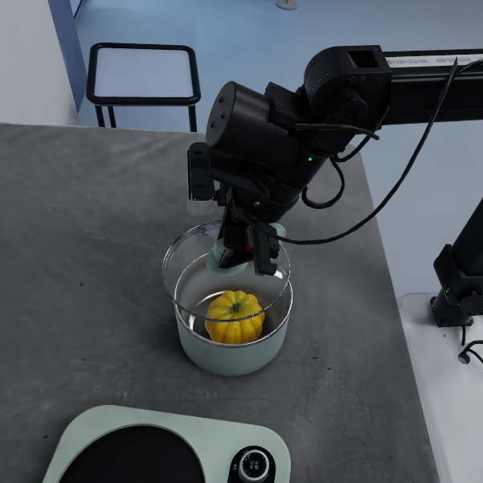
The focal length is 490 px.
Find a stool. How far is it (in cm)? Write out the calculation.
Position in the image: (150, 70)
Edge pixels: (86, 83), (200, 89)
Size in pixels = sqrt((200 - 86)^2 + (89 - 83)^2) = 114 px
Actual size ≈ 34.4 cm
Distance from the camera = focal length * actual size / size in pixels = 490 * 34.4 / 114 = 147.9 cm
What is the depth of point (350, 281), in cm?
81.0
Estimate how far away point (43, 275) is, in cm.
73.3
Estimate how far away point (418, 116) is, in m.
0.435
